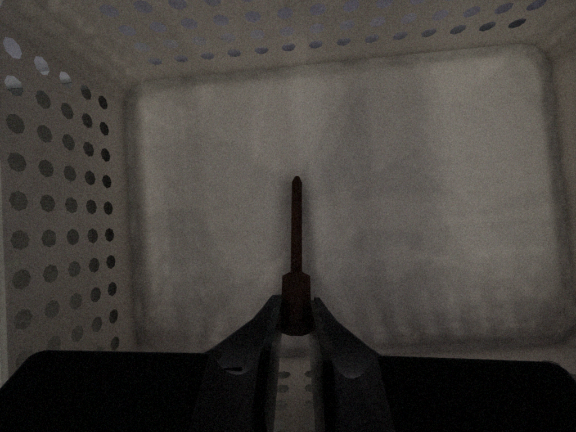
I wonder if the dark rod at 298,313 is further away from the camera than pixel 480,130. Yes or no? no
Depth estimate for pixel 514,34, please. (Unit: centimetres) 17.4
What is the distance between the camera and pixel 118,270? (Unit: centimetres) 18.1
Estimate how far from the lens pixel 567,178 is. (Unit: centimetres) 17.7
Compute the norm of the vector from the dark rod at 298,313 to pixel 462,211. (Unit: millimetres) 130
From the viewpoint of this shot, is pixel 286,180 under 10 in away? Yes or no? yes
